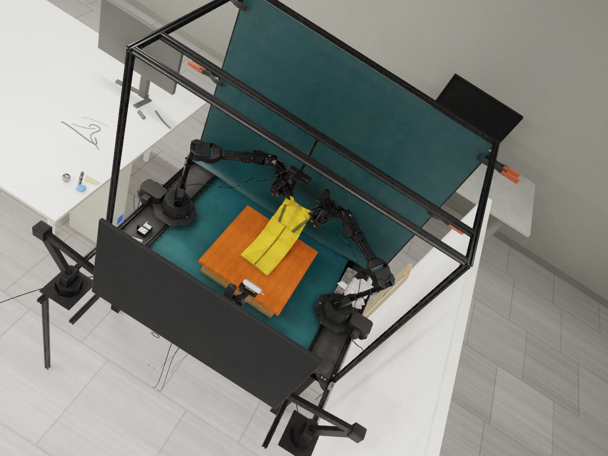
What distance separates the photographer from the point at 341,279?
254.0cm

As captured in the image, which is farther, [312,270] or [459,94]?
[459,94]

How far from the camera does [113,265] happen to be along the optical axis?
1507 millimetres

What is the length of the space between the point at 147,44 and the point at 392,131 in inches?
42.14

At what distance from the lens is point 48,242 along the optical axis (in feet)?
5.758

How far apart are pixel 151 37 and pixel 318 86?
81.3cm

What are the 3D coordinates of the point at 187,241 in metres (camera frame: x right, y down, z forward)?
(-0.566, 0.066, 2.314)

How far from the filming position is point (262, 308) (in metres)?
2.210

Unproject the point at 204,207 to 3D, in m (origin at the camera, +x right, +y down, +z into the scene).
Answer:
(-0.515, -0.107, 2.482)

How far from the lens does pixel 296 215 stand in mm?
2284

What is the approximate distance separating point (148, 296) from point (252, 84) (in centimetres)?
114.7

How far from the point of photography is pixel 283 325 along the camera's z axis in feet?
7.340

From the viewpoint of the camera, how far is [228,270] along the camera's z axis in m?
2.179

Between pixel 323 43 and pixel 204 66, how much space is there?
641 mm

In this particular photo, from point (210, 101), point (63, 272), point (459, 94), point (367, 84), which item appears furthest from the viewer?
point (459, 94)

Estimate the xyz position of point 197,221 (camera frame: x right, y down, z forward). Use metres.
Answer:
(-0.538, -0.032, 2.409)

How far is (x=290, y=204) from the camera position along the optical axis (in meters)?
2.280

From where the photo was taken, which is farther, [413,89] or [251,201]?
[251,201]

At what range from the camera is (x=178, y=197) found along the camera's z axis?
2209 mm

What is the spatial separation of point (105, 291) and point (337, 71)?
125.8cm

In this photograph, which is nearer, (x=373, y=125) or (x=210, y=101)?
(x=210, y=101)

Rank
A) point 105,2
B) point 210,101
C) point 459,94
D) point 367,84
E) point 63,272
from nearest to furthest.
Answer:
point 210,101 → point 63,272 → point 367,84 → point 105,2 → point 459,94

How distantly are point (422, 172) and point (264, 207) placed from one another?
2.958ft
